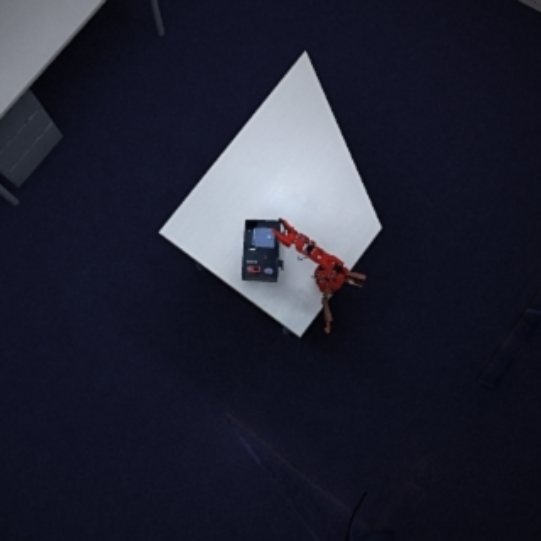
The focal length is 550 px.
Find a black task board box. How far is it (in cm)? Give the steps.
Pixel: (264, 240)
Edge pixels: (262, 219), (262, 282)
Apparent size = 282 - 219 = 63 px
Physical size ≈ 27.3 cm
Depth = focal length · physical size / apparent size = 550 · 27.3 / 63 = 238.3 cm
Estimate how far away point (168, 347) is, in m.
3.083
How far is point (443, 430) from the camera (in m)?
2.836
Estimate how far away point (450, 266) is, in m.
3.038
